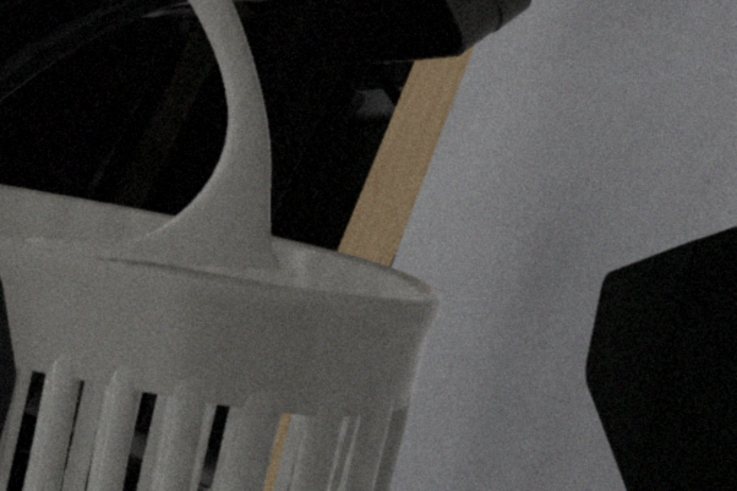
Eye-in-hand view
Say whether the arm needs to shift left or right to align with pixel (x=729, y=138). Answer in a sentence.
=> Relative to the end effector, pixel (x=729, y=138) falls on the right.
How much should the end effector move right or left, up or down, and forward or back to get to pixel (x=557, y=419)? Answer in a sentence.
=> I can touch pixel (x=557, y=419) with my fingertips by moving 9.9 cm to the right, 20.7 cm down and 20.6 cm forward.
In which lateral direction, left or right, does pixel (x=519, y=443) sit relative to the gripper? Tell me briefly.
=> Measured against the claw, pixel (x=519, y=443) lies right.
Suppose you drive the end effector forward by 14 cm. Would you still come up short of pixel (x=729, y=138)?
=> yes
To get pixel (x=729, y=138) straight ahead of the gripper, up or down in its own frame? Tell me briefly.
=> Move down.
